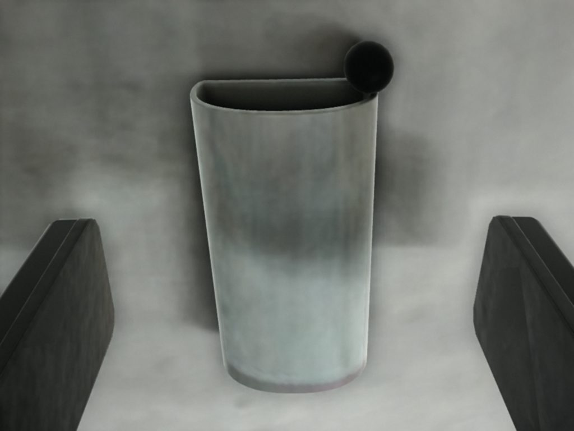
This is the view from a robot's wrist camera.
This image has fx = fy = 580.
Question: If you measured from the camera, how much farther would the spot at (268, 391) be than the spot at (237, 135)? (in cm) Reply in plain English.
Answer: The spot at (268, 391) is farther from the camera than the spot at (237, 135) by 2.5 centimeters.

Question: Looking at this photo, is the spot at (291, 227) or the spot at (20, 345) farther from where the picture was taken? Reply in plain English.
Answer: Checking the spot at (291, 227) against the spot at (20, 345), the farther from the camera turns out to be the spot at (291, 227).

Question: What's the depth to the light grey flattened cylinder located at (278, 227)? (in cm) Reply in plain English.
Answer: By my estimate, the light grey flattened cylinder located at (278, 227) is 8.6 centimeters from the camera.

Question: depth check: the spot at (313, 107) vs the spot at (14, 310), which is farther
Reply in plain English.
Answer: Seen from the camera, of the spot at (313, 107) and the spot at (14, 310) the further one is the spot at (313, 107).

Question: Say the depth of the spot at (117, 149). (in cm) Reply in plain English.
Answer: The spot at (117, 149) has a depth from the camera of 9.7 centimeters.

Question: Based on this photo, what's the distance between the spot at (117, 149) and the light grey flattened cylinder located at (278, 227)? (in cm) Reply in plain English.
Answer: The distance separating the spot at (117, 149) and the light grey flattened cylinder located at (278, 227) is roughly 3.1 centimeters.

